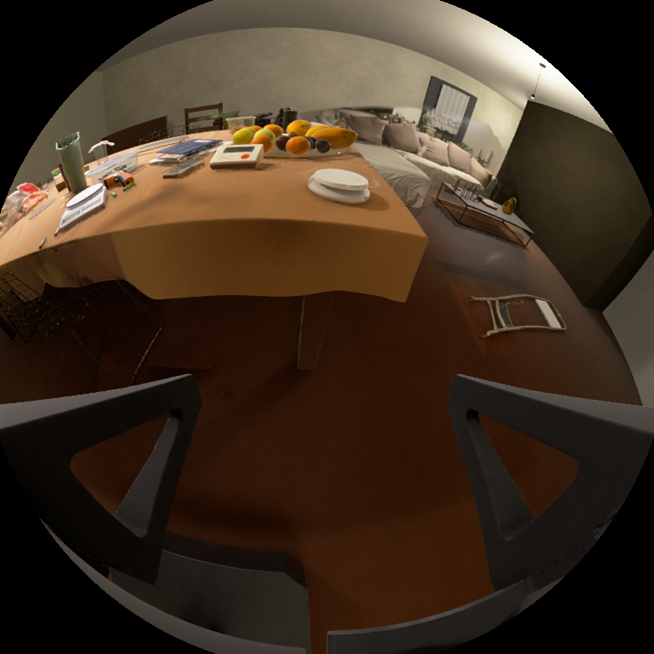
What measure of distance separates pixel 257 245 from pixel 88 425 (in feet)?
1.228

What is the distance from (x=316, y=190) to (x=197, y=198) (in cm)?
23.3

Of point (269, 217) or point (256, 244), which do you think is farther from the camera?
point (256, 244)

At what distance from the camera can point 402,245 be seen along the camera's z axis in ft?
1.271

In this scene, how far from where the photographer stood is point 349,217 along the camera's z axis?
1.214ft

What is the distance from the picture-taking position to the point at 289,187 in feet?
1.385

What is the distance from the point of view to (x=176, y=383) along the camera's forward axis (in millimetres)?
68

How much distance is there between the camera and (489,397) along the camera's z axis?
5.8 centimetres

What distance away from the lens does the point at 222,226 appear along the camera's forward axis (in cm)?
33.0

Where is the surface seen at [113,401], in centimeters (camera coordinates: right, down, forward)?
(-5.2, 1.8, 4.0)

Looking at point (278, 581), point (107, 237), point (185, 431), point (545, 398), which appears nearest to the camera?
point (545, 398)

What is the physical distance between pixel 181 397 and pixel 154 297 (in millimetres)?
474

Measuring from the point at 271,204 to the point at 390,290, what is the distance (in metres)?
0.286

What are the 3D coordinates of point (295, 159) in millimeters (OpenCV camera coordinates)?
(-92, -489, 570)

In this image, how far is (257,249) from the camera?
370mm

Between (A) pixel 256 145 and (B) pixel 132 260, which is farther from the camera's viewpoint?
(A) pixel 256 145

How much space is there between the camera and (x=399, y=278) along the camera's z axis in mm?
448
